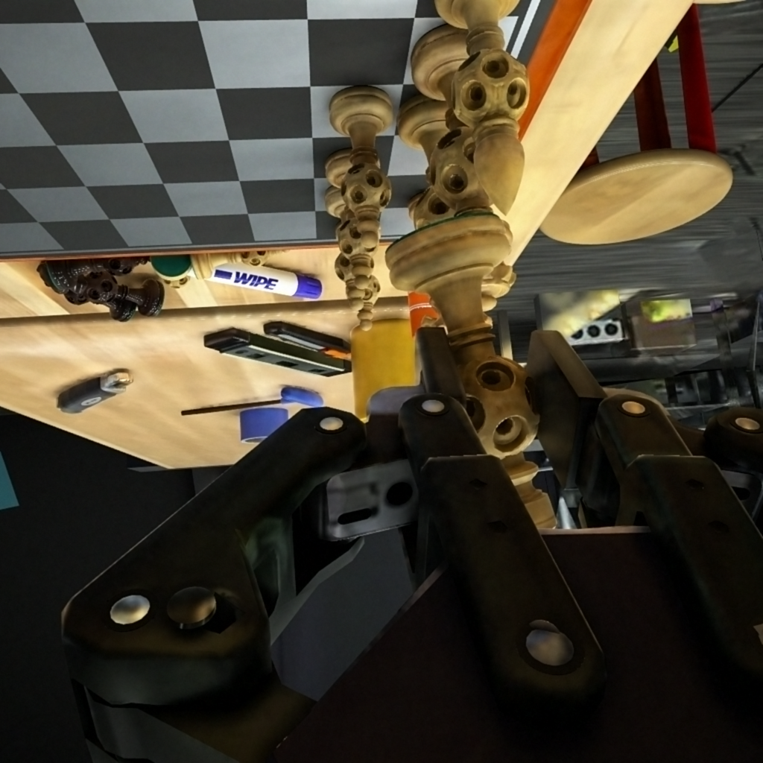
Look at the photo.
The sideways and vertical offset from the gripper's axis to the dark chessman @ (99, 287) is 22.1 centimetres left and 10.0 centimetres down.
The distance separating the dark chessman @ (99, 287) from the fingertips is 41.6 centimetres.
